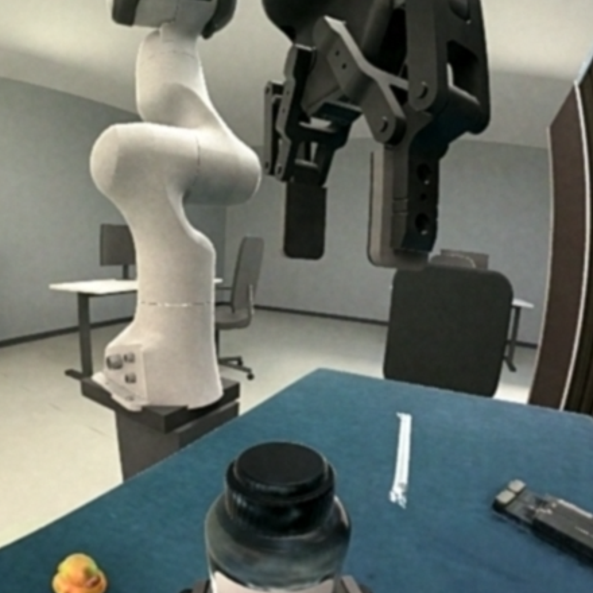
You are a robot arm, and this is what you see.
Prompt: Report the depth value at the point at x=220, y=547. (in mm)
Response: 107 millimeters.

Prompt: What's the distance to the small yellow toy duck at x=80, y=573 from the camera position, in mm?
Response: It's 153 millimeters away.

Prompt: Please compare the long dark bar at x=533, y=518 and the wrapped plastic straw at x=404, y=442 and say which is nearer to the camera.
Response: The long dark bar, by the look of it.

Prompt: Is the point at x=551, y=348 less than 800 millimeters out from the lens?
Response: no

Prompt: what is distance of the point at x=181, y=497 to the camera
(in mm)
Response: I'd estimate 302 millimeters.

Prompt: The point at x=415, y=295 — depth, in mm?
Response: I'd estimate 1234 millimeters.

